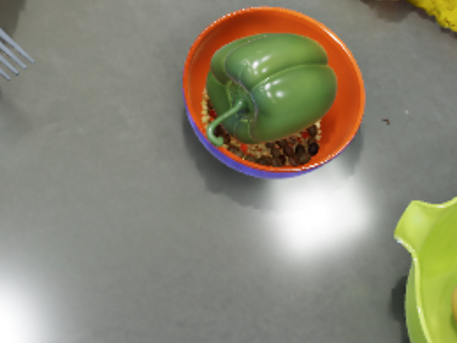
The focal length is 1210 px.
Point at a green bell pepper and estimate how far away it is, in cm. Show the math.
Pixel: (285, 69)
Edge pixels: (205, 90), (337, 90)
Size in the image = 337 - 205 = 132 px
True size ~ 9.6 cm
Distance = focal length * true size / size in the image = 1210 * 9.6 / 132 = 88.0 cm
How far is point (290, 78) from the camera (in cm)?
84.4
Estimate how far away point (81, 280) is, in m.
0.837
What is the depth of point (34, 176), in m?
0.860
